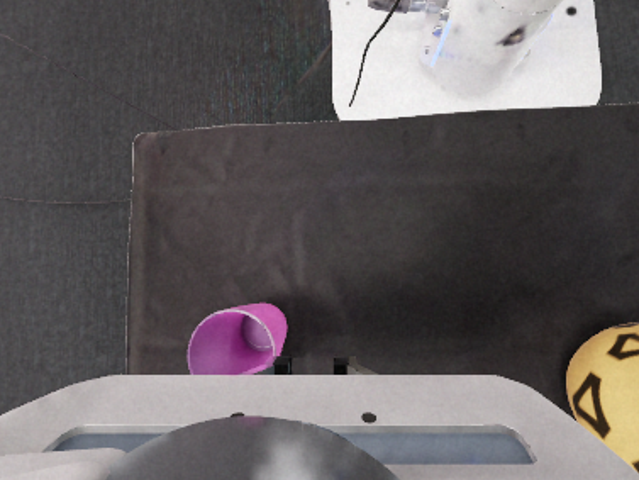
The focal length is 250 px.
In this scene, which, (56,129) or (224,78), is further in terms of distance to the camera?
(56,129)

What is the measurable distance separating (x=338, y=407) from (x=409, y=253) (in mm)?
222

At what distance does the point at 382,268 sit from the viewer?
0.290m

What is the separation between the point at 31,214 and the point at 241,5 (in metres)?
1.119

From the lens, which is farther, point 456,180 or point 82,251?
point 82,251

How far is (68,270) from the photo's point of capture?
3.203 feet

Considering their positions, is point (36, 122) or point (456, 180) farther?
point (36, 122)

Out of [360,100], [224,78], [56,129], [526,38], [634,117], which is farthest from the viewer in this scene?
[56,129]

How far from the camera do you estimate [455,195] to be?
284mm

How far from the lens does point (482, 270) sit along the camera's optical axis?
276 millimetres

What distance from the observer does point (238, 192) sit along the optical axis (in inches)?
12.48

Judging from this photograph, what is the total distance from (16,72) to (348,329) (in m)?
1.644

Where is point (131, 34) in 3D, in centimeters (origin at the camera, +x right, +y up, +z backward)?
(-72.3, 80.4, -100.1)

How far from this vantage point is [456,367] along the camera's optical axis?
274 millimetres

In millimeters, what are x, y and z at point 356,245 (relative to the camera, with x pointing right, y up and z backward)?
(47, -5, -295)

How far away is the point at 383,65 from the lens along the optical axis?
44.3 centimetres

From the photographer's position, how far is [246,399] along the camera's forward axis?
0.333ft

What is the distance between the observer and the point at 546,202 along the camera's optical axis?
0.270 meters

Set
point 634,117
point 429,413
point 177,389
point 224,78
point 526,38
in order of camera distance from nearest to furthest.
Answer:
point 429,413, point 177,389, point 634,117, point 526,38, point 224,78

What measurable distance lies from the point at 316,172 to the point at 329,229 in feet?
0.240

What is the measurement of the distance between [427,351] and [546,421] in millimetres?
213

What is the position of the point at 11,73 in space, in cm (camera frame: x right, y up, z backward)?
(-121.7, 66.6, -105.7)

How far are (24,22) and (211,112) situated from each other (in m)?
0.899
